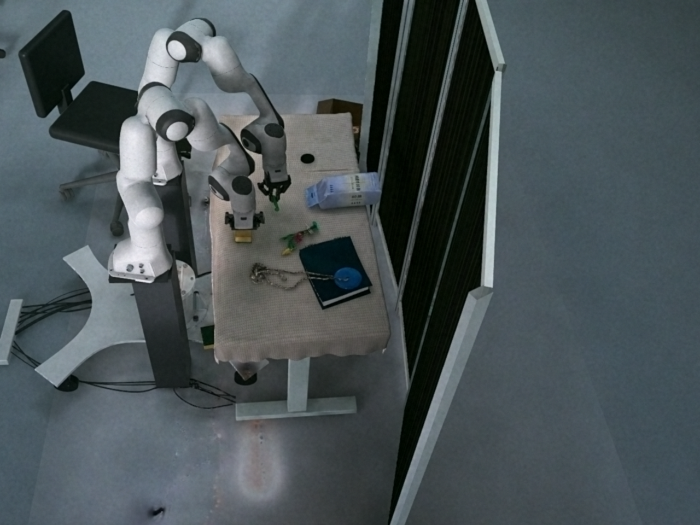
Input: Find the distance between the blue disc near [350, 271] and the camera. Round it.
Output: Looks like 9 ft.
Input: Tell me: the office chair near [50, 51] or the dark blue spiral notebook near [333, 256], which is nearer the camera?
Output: The dark blue spiral notebook is closest.
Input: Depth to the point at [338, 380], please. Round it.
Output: Estimated at 10 ft.
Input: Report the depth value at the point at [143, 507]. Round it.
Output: Around 9 ft.
